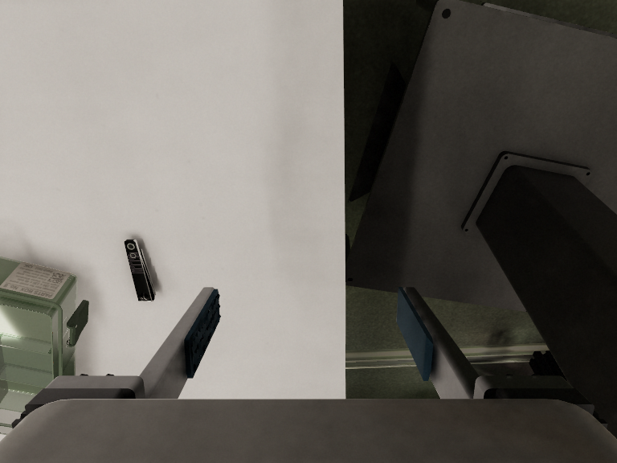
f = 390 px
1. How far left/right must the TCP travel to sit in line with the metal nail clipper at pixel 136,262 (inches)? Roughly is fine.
5 in to the left, approximately.
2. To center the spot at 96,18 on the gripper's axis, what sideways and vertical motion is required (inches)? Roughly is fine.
Go 4 in to the left and 6 in up.
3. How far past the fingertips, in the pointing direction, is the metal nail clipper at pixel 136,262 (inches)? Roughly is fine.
3 in ahead.
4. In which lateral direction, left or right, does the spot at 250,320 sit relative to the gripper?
Should be left.
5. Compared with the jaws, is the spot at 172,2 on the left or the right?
Looks like left.
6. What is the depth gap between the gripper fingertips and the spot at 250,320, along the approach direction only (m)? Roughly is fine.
Estimated 0.11 m.
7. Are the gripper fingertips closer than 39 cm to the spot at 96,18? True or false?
true
